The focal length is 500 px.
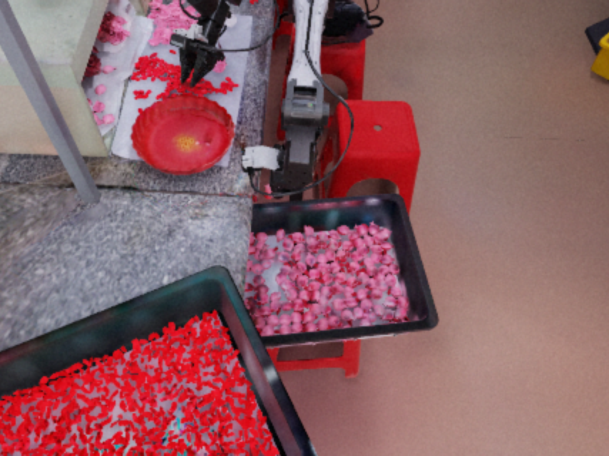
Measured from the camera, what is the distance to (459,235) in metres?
2.04

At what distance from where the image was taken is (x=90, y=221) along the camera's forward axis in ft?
3.71

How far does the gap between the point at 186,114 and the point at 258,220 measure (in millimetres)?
339

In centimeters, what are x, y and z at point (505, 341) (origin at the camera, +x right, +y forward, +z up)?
(71.6, 180.8, -40.4)

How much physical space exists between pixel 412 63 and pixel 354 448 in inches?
74.22

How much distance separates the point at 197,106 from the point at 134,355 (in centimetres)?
66.7

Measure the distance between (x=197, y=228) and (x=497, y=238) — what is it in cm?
136.3

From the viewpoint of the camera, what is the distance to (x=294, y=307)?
50.24 inches

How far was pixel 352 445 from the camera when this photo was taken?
5.208 ft

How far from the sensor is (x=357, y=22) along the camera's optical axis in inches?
72.84

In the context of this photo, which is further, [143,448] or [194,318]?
[194,318]

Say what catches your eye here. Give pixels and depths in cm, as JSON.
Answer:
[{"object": "red scalloped tray", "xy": [173, 138], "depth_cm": 127.4}]

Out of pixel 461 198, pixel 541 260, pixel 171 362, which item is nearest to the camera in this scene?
pixel 171 362

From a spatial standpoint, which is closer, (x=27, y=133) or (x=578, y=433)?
(x=27, y=133)

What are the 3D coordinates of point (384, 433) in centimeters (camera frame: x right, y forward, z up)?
(25.5, 161.2, -66.0)

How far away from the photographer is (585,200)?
2177 millimetres

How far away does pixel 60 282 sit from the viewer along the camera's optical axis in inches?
41.20

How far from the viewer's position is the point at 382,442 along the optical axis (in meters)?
1.60
